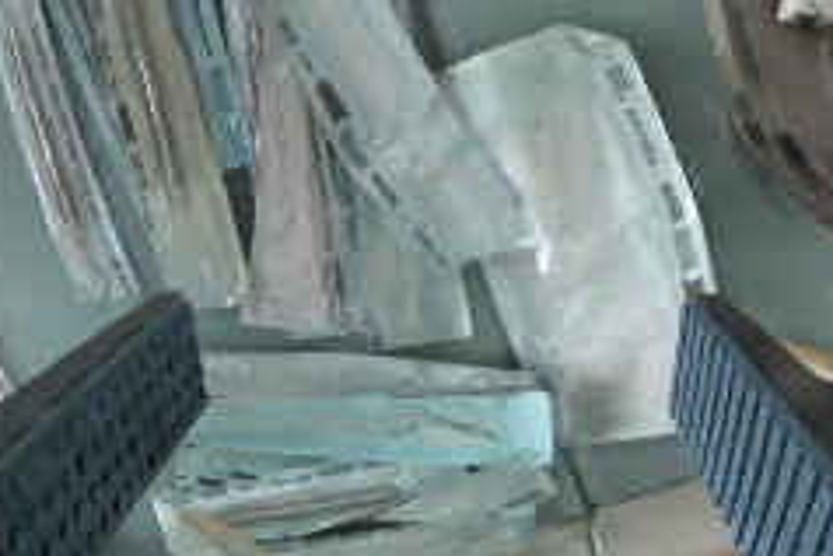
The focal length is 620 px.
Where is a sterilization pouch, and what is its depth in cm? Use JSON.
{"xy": [36, 106], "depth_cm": 24.2}
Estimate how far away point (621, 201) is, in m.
0.25
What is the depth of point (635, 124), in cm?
24.2
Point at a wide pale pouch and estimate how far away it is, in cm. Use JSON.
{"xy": [628, 190], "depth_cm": 25.2}
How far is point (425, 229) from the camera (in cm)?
26.0
